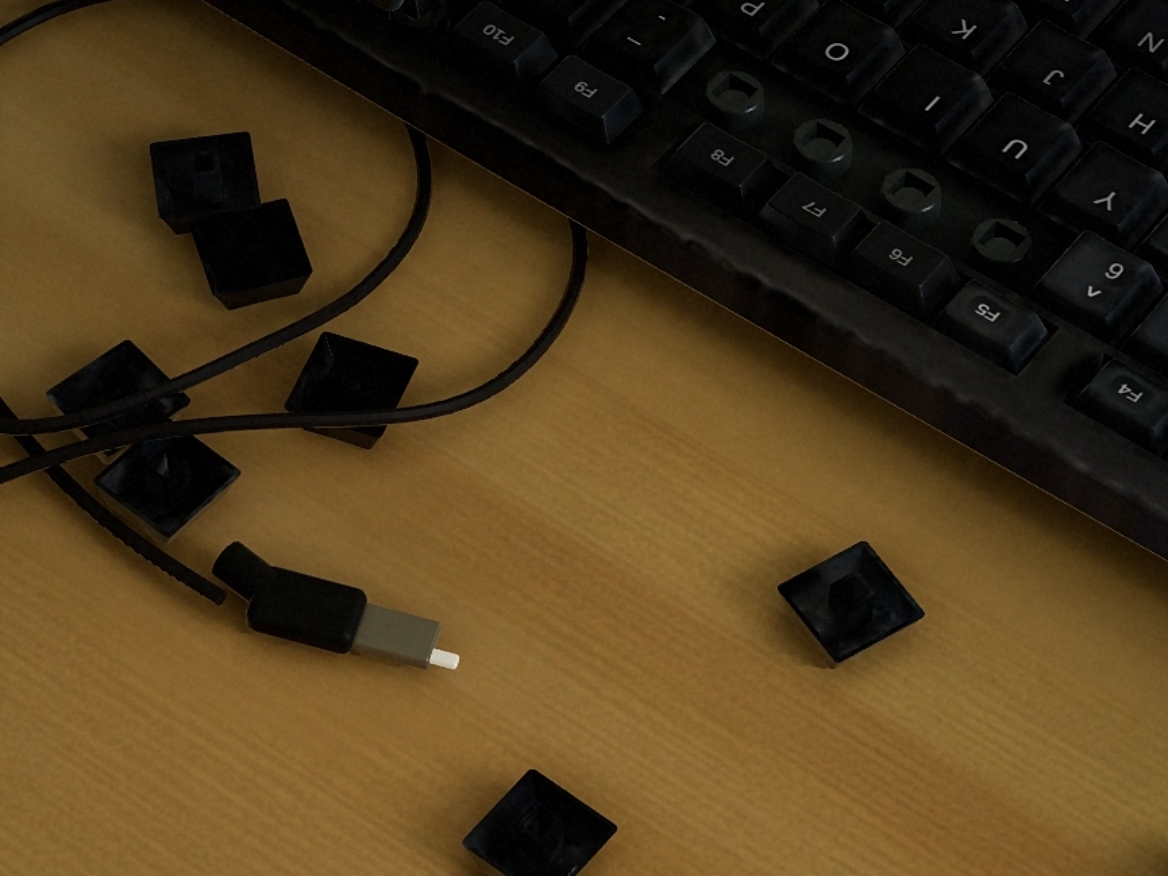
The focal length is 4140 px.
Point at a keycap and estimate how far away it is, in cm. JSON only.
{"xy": [847, 604], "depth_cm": 68.1}
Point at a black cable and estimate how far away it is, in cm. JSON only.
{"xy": [317, 320], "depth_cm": 71.8}
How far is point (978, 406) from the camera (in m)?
0.693
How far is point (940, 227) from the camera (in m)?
0.726
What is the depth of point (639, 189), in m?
0.720
